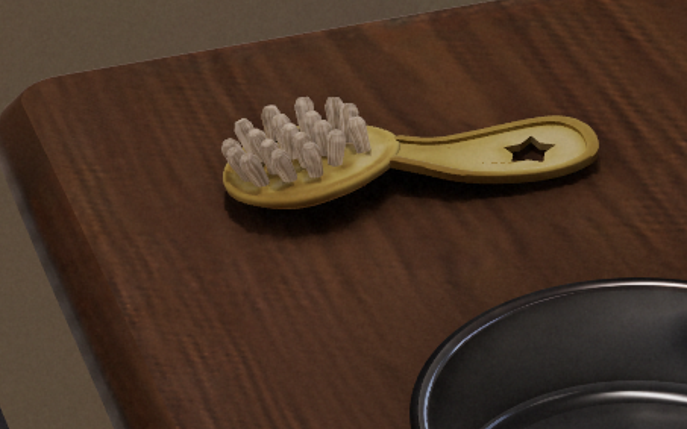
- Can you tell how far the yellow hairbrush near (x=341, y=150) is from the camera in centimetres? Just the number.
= 63.9
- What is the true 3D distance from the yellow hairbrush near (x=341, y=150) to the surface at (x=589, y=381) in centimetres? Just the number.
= 11.3
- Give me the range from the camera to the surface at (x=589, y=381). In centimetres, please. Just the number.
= 56.0
